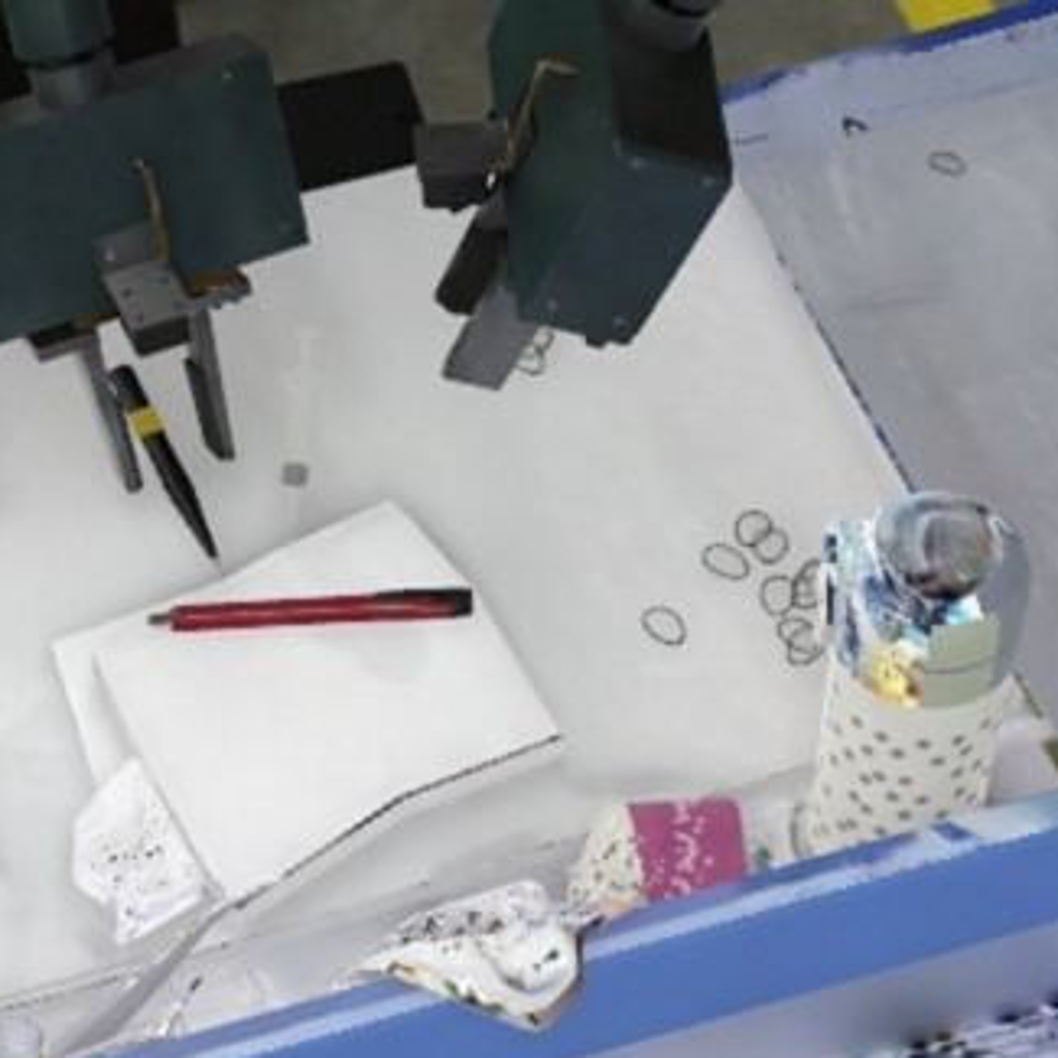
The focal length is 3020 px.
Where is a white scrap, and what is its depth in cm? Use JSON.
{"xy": [144, 867], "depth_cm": 115.2}
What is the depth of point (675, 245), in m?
1.028
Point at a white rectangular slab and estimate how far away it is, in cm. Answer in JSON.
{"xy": [271, 799], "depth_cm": 116.3}
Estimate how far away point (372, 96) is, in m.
2.161
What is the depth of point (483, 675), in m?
1.192
